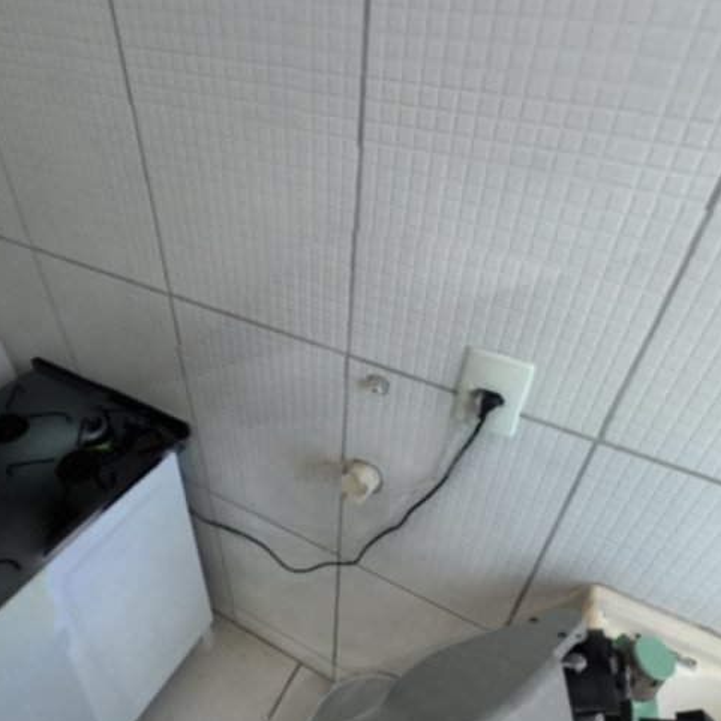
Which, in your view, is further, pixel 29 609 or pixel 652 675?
pixel 29 609

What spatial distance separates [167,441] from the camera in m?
1.08

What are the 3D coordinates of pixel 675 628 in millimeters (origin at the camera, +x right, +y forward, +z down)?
(440, 729, 379)

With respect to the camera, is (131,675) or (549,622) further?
(131,675)

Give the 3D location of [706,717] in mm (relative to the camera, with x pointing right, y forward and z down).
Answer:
(309, 463, 321)

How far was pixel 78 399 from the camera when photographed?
1.17m

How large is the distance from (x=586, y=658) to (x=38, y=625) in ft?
2.85

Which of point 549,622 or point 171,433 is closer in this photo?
point 549,622

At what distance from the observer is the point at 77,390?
3.869 ft

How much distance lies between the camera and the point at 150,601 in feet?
3.69

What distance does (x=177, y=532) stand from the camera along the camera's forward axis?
1139 mm

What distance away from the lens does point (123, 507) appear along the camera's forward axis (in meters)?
0.95

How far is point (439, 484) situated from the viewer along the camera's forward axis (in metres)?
0.79

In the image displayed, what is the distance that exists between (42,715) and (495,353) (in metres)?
1.04

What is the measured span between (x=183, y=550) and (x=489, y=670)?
97.9cm

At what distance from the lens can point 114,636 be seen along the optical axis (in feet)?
3.42

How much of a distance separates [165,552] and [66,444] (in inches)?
12.42
